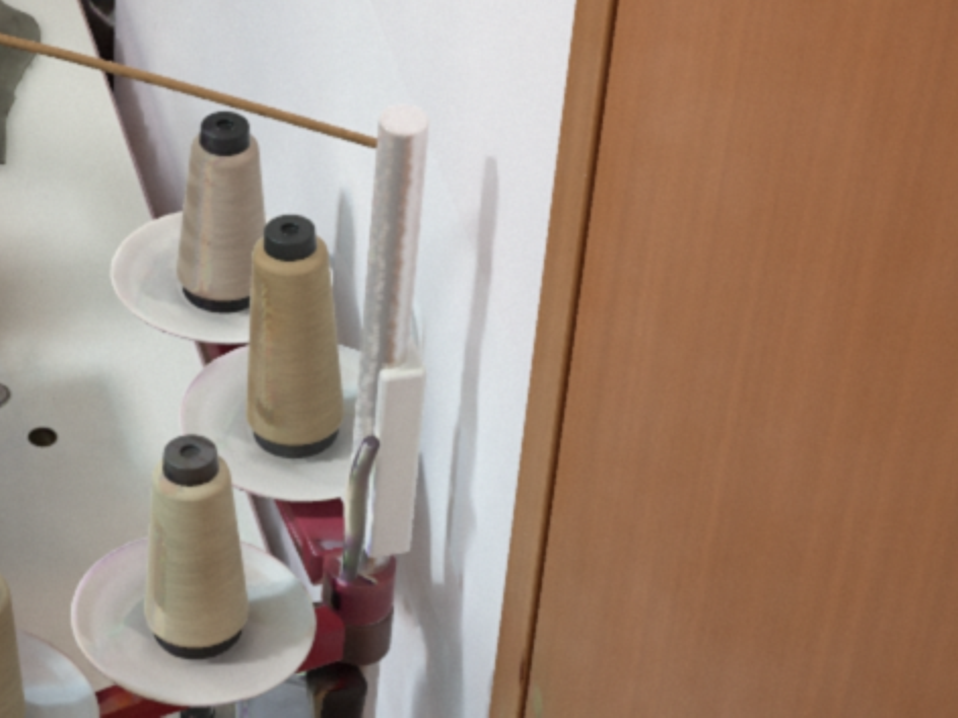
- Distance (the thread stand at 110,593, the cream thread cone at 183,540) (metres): 0.1
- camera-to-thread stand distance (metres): 1.8
